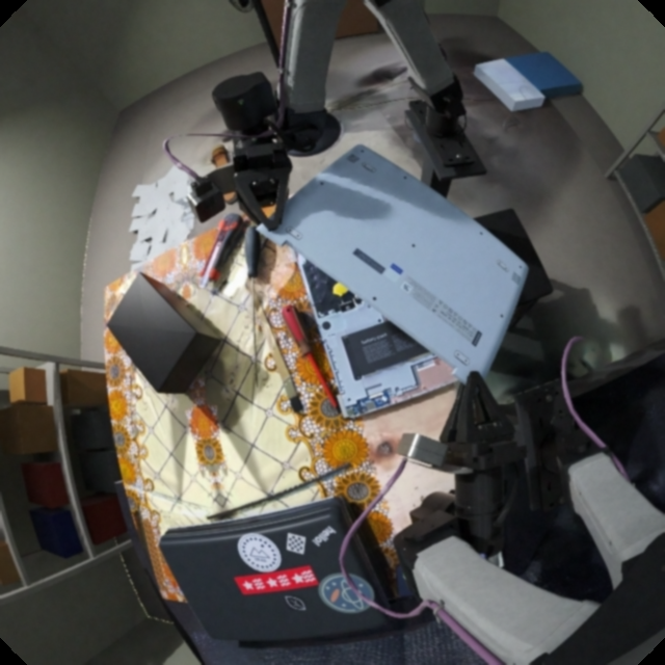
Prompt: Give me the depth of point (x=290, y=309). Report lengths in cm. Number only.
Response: 50.4

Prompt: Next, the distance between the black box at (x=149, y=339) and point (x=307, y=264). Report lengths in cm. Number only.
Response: 30.6

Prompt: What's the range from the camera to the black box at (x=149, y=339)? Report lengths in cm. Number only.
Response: 47.2

